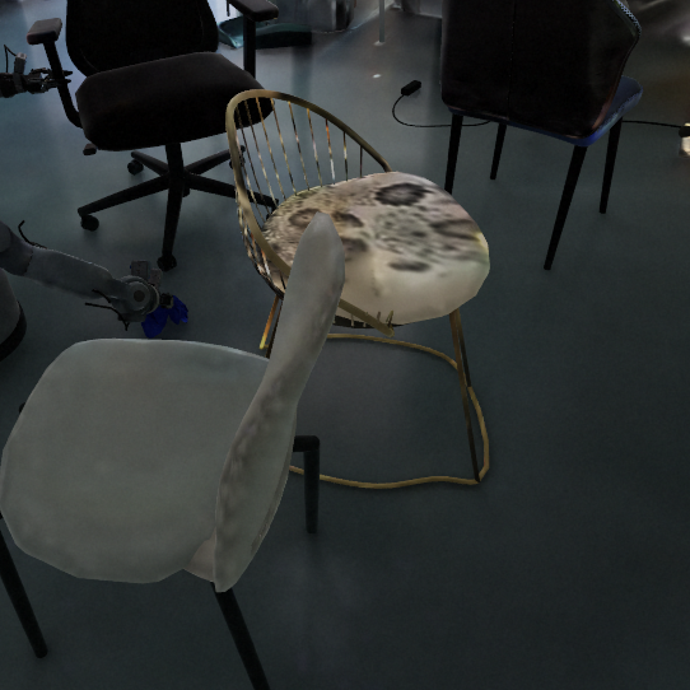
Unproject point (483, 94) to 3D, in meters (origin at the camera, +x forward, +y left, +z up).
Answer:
(1.718, -0.335, 0.627)

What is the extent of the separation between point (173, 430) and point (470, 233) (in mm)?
704

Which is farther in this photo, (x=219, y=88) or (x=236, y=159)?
(x=219, y=88)

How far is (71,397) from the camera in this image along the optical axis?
1.00 meters

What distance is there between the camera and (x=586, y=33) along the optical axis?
146.7 centimetres

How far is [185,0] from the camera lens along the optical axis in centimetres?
197.1

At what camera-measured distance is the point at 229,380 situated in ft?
3.42

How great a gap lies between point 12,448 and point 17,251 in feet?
1.61

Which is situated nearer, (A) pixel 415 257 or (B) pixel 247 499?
(B) pixel 247 499

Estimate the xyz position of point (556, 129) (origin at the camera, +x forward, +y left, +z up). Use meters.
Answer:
(1.699, -0.500, 0.525)

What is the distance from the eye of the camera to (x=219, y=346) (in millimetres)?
1121

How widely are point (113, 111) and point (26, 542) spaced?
1255 millimetres

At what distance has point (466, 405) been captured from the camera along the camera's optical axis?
4.459ft

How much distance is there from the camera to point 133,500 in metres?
0.88

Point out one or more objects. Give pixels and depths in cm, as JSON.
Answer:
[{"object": "white chair", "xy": [148, 489], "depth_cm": 89.1}, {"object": "black office chair", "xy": [153, 97], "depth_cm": 173.9}, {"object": "gold wire chair", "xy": [252, 227], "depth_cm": 106.6}, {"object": "upholstered chair", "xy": [569, 66], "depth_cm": 153.3}]

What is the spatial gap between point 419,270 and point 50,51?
120.5 cm

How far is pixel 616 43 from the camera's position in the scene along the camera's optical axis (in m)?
1.50
